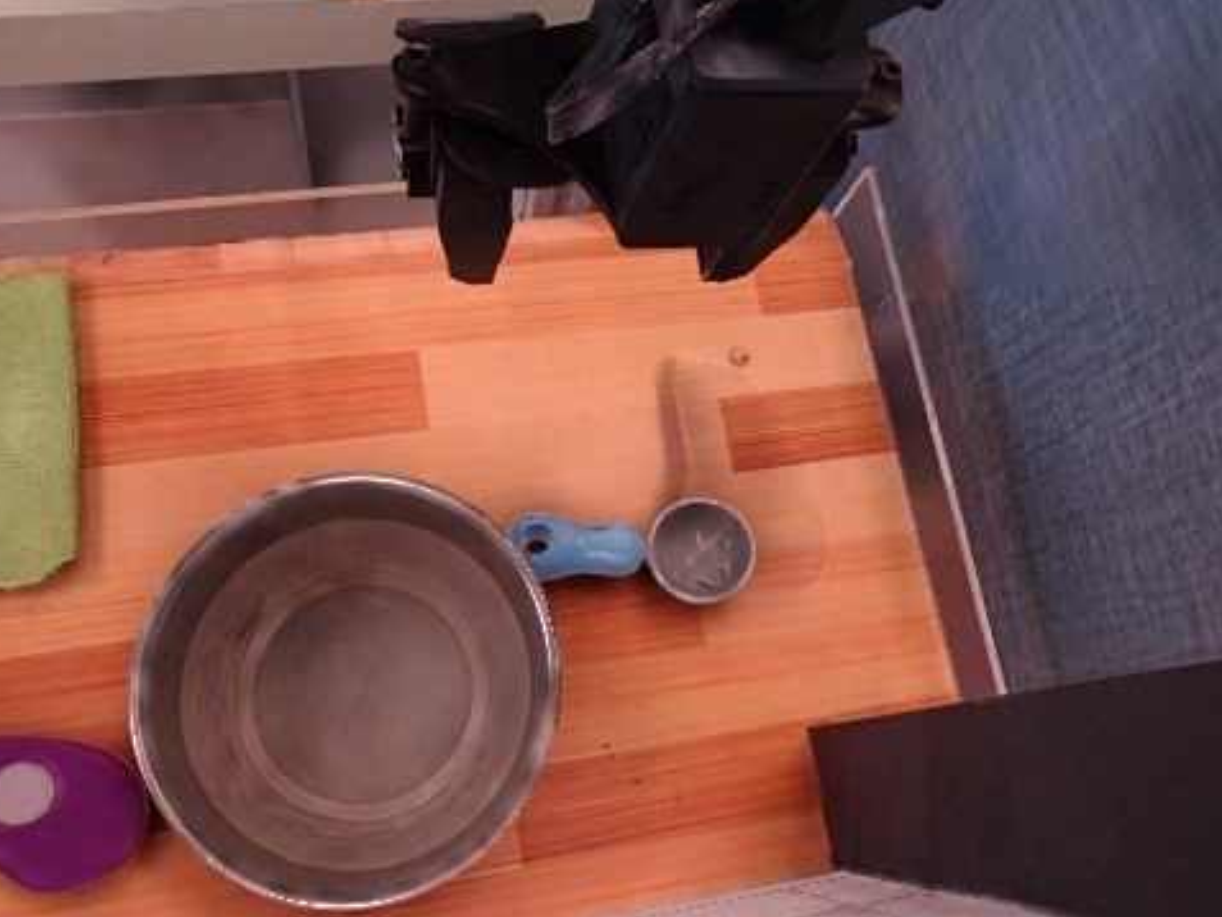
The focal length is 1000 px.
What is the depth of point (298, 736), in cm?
31.9
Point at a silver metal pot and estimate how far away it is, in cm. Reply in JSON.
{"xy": [290, 654], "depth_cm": 32.5}
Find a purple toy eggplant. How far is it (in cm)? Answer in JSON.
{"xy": [32, 795], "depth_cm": 29.6}
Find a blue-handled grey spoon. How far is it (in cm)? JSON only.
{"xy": [690, 559], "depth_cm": 35.1}
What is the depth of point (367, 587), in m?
0.334
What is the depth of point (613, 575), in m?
0.337
